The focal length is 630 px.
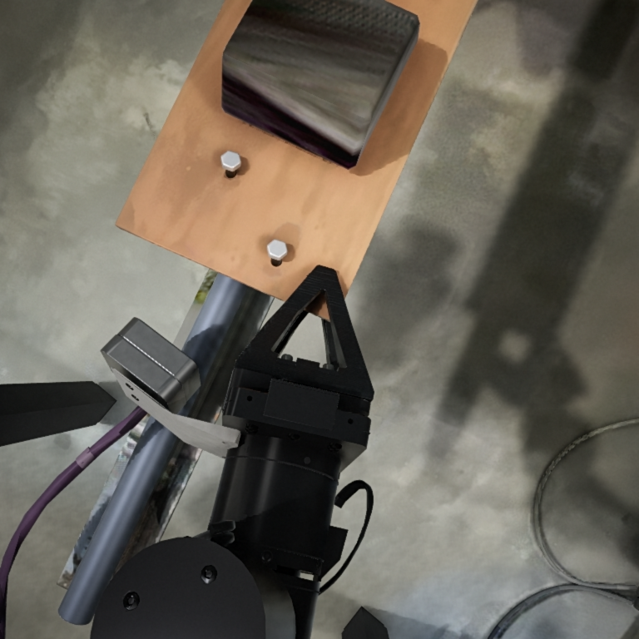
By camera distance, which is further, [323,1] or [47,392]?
[47,392]

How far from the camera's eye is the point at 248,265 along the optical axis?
0.349 metres

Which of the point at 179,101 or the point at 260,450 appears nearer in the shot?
the point at 260,450

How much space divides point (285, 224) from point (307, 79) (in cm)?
8.0

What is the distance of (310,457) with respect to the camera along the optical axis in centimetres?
29.0

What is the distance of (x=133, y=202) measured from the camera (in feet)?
1.152

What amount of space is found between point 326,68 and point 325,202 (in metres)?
0.074

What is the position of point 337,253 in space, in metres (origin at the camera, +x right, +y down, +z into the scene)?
(0.010, -0.037, 0.350)

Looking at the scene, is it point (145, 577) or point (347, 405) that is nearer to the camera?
point (145, 577)

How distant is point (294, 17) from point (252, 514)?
0.238 m

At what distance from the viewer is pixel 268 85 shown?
0.308 meters

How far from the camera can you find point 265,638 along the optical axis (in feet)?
0.629

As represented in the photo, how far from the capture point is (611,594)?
1.086 metres

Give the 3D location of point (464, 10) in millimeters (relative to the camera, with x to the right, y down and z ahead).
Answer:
(84, -178, 362)

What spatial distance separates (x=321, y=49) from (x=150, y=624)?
0.259 meters

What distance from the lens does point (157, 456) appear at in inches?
14.20

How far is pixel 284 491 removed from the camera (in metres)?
0.280
